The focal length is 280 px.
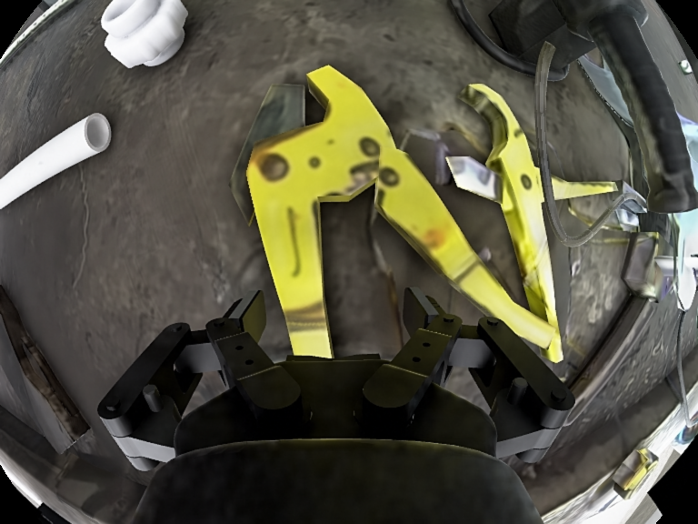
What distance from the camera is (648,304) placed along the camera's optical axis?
157 millimetres

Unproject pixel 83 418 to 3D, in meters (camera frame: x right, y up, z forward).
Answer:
(-0.289, -0.171, 0.167)

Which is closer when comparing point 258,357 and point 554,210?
point 258,357

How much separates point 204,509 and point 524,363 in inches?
3.61

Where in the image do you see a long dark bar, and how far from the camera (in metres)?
(639,253), 0.161 metres

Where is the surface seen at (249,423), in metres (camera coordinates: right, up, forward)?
(-0.024, -0.039, 0.057)

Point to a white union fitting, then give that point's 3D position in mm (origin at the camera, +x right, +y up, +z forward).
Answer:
[134,33], at (-145, 154, 100)

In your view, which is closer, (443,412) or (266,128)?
(443,412)

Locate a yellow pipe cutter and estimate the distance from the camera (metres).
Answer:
(304, 166), 0.138 metres

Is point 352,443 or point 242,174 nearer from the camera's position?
point 352,443

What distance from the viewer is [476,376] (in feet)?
0.329

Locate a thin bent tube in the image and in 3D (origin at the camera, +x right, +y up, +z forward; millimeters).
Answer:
[540, 84], at (86, 80, 86)

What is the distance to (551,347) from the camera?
0.522 ft

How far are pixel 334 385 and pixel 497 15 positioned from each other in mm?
276

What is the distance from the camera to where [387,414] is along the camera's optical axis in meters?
0.054

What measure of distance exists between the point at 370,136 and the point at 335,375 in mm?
118

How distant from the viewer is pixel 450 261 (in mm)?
142

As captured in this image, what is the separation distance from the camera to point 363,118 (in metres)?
0.136

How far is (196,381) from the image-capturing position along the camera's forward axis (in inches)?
3.82

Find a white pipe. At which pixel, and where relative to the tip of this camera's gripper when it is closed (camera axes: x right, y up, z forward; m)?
[65,149], offset (-0.209, 0.109, -0.034)

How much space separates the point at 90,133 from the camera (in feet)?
0.462

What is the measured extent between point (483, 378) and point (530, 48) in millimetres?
220
